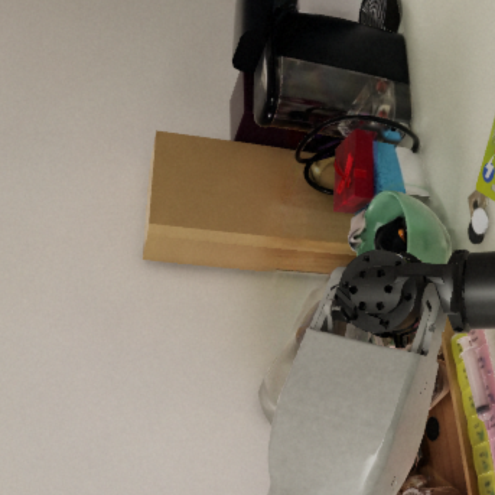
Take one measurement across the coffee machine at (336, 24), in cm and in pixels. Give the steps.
Actual size ~ 24.9 cm
Edge pixels: (233, 28), (401, 22)
Apparent size = sqrt((401 - 233)**2 + (28 - 22)**2) = 168 px
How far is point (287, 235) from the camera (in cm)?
81.4
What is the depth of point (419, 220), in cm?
64.6
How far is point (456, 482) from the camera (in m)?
0.579
